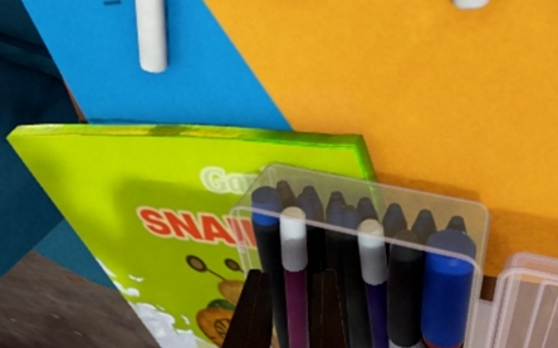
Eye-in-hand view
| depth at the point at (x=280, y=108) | 189 mm |
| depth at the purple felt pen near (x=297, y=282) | 193 mm |
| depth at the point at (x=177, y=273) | 278 mm |
